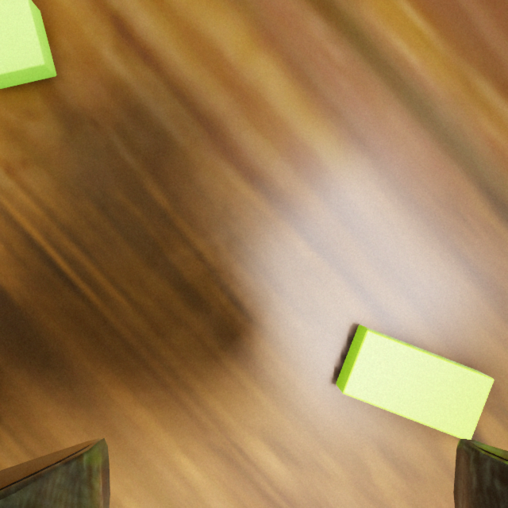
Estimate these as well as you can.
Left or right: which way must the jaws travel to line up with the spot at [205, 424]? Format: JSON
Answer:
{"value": "left"}
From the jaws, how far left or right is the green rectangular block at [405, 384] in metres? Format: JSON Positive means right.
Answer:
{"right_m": 0.055}
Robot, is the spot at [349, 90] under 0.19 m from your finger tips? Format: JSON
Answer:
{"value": true}
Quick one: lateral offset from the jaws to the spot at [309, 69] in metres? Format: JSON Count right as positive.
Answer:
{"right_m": 0.019}
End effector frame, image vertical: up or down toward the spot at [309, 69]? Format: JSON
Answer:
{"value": "up"}
